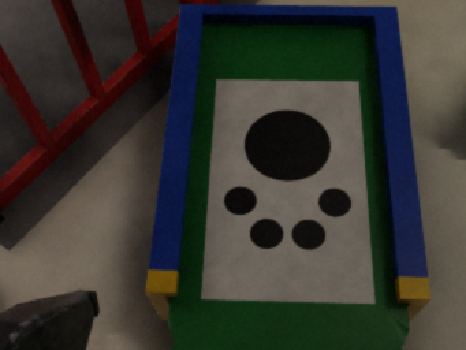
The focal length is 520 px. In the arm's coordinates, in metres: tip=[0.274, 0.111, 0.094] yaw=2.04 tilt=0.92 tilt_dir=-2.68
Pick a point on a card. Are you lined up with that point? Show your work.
Card: pixel (280, 100)
Going straight down, the gripper lands at: (292, 336)
Gap right in the picture ≈ -0.003 m
Gap up in the picture ≈ 0.073 m
Picture right, in the arm's axes = (cos(yaw), sin(yaw)) = (cos(2.04), sin(2.04)) = (-0.452, 0.892)
Picture up, in the arm's axes = (-sin(yaw), cos(yaw)) = (-0.892, -0.452)
Move = gap right × picture right + gap up × picture up = -0.003 × (-0.452, 0.892) + 0.073 × (-0.892, -0.452) = (-0.064, -0.036) m
Target = tip + move = (0.274, 0.111) + (-0.064, -0.036) = (0.210, 0.075) m
Length of the move = √((-0.064)² + (-0.036)²) = 0.073 m
Lined up (within 0.02 m)? 0.073 ≥ 0.02, so no
